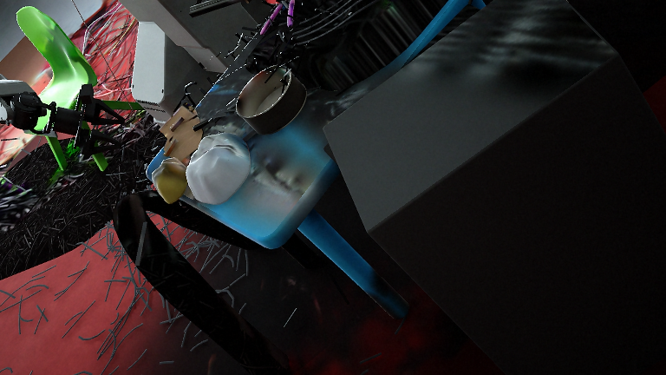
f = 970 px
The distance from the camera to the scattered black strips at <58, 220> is 3.5 m.
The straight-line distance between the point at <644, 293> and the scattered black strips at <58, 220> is 2.3 m.
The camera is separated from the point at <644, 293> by 1.7 m.
